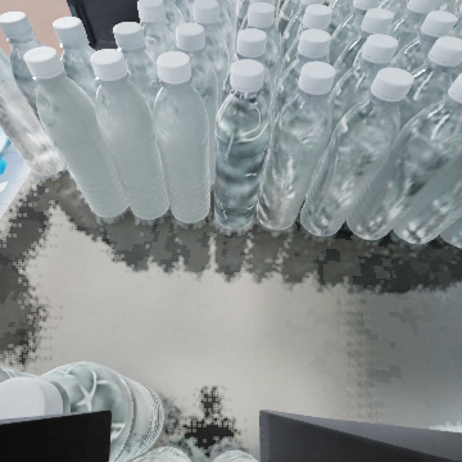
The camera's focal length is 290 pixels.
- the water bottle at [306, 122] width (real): 5 centimeters
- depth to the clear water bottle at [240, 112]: 26 centimeters
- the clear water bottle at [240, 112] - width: 5 centimeters
